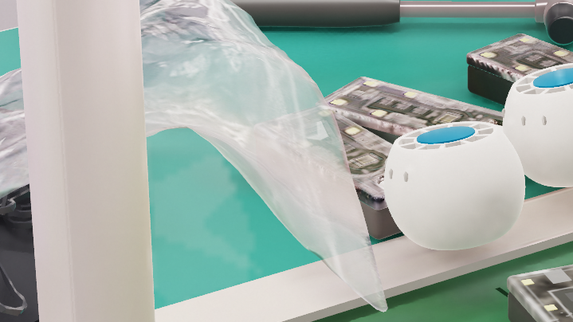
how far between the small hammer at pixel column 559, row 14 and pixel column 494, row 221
That's roughly 28.2 cm.
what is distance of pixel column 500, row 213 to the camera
Depth: 113.1 cm.
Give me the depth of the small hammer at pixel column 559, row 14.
Estimated at 138.6 cm.
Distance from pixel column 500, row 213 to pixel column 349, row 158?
Looks like 10.9 cm.
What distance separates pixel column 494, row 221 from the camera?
I'd estimate 113.1 cm.
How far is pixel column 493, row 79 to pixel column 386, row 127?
I get 9.2 cm.
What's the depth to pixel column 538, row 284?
111.2 cm from the camera.
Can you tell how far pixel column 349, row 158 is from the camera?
121.5 cm or so.
